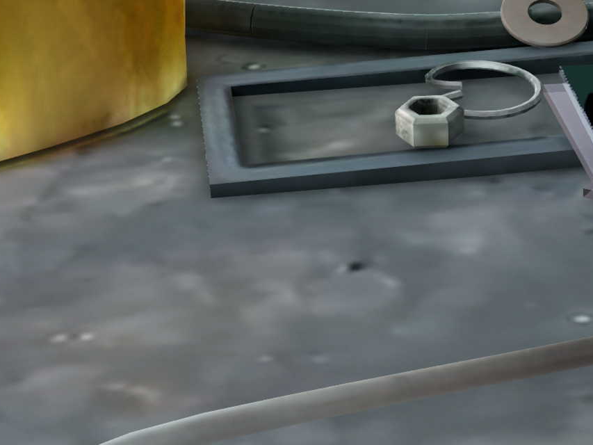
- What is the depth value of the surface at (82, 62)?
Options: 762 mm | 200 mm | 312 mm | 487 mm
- 487 mm
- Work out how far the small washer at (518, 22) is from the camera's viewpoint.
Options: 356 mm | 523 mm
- 523 mm
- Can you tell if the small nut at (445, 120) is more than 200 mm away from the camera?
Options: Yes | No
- Yes
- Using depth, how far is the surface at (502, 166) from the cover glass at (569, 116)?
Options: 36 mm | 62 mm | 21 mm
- 21 mm
